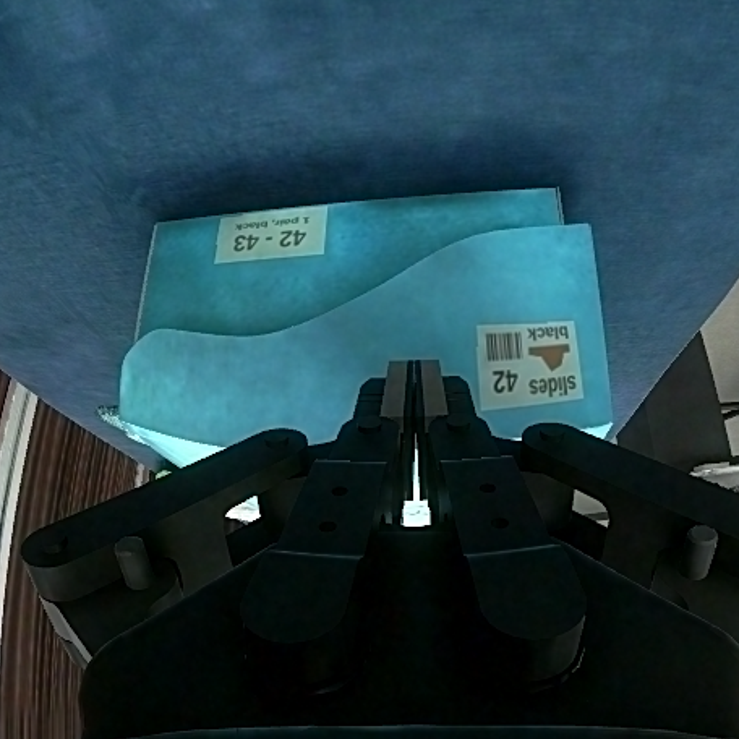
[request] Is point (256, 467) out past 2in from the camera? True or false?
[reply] true
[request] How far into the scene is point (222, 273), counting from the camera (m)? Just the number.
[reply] 0.251
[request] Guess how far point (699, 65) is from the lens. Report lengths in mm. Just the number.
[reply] 173
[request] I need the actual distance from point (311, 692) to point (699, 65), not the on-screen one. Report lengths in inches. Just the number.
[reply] 9.1
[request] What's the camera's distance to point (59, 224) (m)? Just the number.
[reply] 0.269
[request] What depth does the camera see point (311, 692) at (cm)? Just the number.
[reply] 5.8
